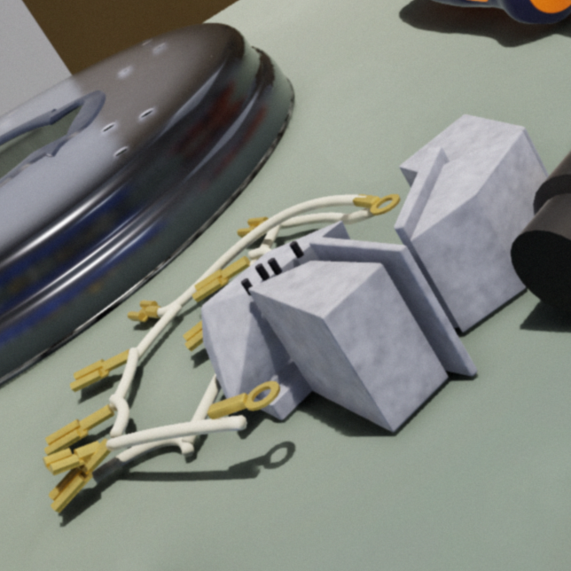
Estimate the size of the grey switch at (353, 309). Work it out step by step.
True size ≈ 3.6 cm
Opposite edges: (309, 241), (417, 407)
Apparent size = sqrt((417 - 309)^2 + (407 - 241)^2) = 198 px
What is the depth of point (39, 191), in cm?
33.6
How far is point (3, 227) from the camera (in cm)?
32.4
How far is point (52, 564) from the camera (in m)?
0.209
